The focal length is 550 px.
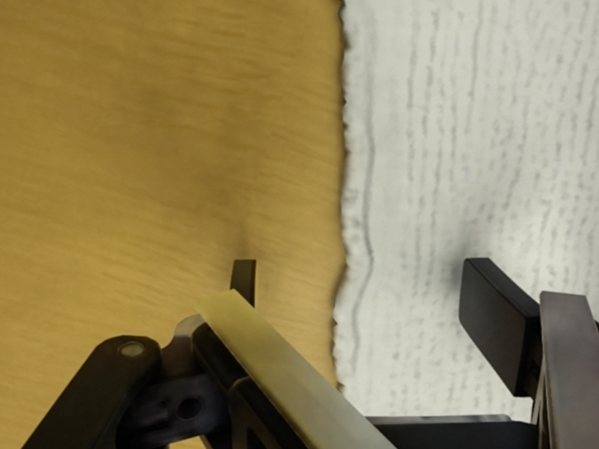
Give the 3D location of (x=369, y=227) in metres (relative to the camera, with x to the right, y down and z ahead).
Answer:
(0.021, 0.001, 0.171)

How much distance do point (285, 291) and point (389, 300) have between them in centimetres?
3.4

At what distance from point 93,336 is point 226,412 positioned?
83 mm

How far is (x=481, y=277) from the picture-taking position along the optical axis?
0.15m

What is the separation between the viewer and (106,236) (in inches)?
6.79

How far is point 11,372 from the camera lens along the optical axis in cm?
18.7

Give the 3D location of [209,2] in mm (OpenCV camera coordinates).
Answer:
(-25, -62, 150)

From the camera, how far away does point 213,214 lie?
172mm

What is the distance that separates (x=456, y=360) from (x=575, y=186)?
0.07 metres

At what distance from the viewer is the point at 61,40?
0.496 feet

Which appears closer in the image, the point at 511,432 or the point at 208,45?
the point at 511,432

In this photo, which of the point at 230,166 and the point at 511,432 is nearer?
the point at 511,432

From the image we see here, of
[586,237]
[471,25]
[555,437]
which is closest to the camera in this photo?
[555,437]

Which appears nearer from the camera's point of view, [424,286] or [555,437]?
[555,437]

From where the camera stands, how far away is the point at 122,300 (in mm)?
180

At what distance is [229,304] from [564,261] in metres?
0.12

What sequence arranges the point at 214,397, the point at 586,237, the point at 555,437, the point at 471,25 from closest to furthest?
the point at 555,437, the point at 214,397, the point at 471,25, the point at 586,237

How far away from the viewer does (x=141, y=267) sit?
0.580ft

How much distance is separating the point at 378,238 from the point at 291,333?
0.04 m

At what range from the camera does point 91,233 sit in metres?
0.17

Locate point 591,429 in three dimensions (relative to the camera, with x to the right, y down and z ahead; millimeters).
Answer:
(42, 29, 83)

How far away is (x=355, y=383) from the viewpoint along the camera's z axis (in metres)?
0.19

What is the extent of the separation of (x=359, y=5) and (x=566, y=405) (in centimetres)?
10.9
